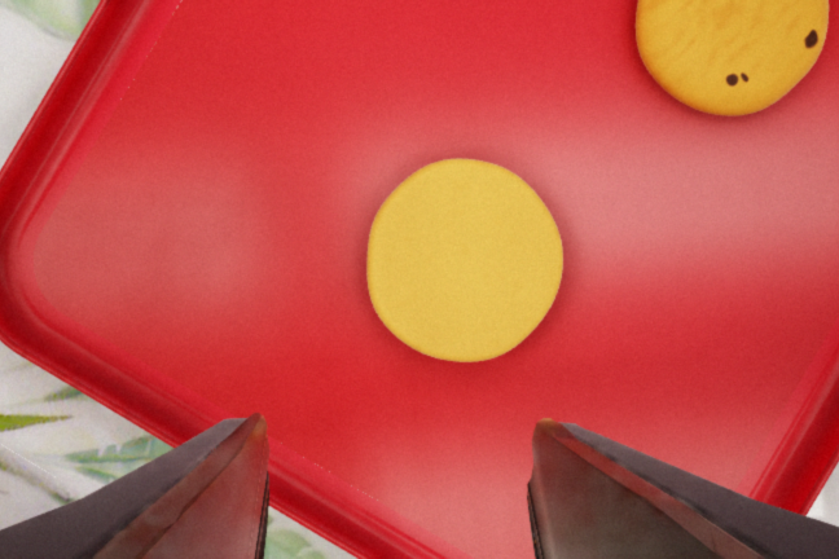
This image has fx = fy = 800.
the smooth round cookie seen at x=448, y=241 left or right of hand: right
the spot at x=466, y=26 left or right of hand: right
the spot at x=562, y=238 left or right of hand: right
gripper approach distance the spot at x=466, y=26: 12 centimeters
